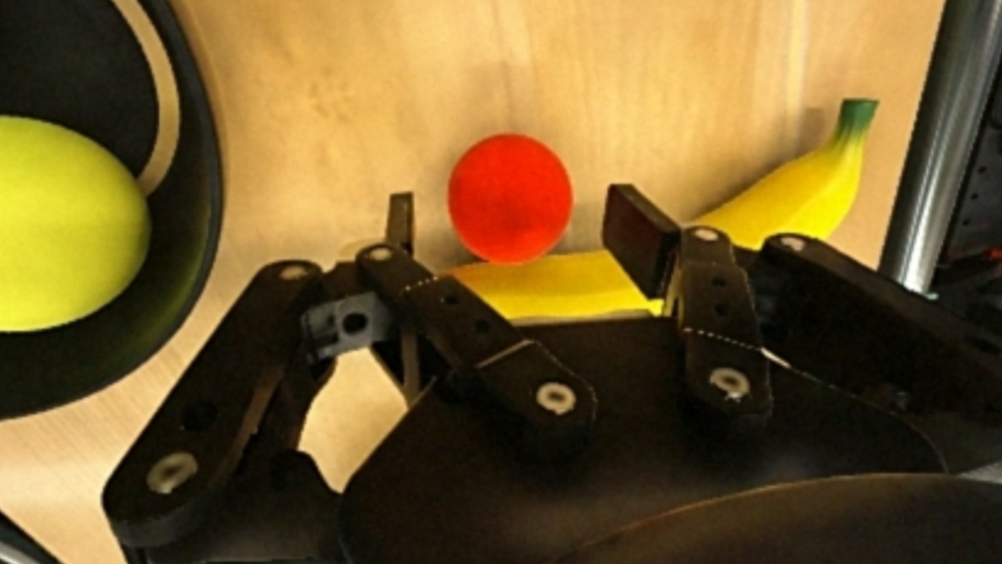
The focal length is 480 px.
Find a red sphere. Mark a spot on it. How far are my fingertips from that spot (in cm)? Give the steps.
Where the fingertips would meet: pixel (506, 210), depth ≈ 16.4 cm
Red sphere: pixel (515, 194), depth ≈ 14.6 cm
Forward = object depth - fingertip depth = 14.6 - 16.4 = -1.8 cm
Right of the fingertips ≈ 0.2 cm
Down from the fingertips ≈ -0.3 cm
Total distance = √(forward² + right² + down²) = √((-1.8)² + 0.2² + (-0.3)²) = 1.8 cm
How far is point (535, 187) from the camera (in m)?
0.148
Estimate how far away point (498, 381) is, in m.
0.068
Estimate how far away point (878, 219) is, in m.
0.226
